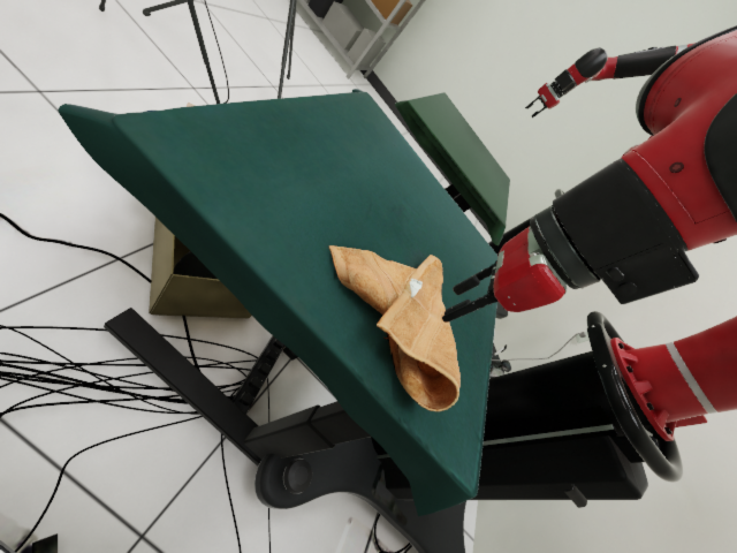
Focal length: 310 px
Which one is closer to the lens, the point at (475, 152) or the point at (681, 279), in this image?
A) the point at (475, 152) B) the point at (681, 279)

B

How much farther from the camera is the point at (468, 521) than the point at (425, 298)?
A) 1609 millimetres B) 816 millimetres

B

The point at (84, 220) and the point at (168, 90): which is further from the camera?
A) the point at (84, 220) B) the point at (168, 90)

B

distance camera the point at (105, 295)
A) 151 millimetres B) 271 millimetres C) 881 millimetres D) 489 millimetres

C

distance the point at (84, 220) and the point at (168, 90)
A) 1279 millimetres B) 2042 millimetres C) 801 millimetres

C

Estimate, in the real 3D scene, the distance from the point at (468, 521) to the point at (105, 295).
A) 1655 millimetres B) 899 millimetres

A

